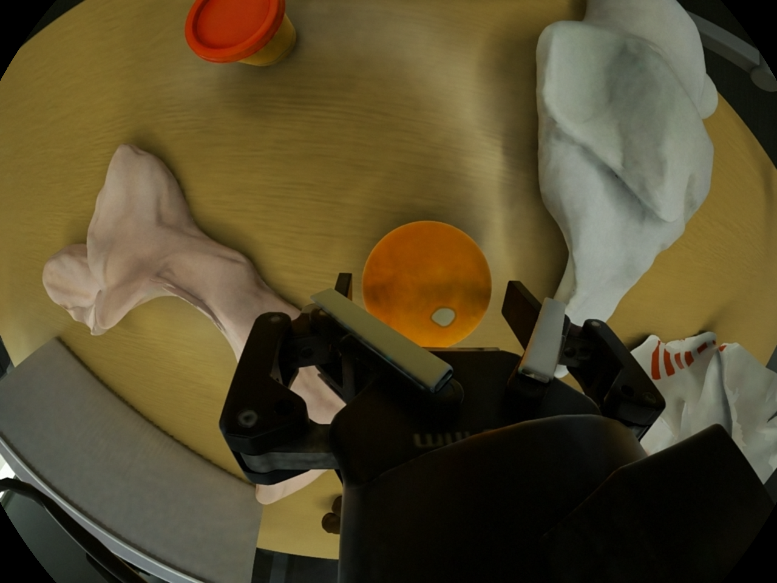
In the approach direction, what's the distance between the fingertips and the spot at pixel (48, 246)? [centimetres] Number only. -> 2.7
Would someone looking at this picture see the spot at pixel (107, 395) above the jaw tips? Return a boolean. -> False
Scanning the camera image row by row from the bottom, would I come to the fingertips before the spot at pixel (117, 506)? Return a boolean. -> False
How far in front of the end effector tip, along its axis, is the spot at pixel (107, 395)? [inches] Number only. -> 0.3
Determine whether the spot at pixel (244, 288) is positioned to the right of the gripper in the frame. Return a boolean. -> False
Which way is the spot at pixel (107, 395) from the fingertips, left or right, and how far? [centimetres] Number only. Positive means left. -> +35.8
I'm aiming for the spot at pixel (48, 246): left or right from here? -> left
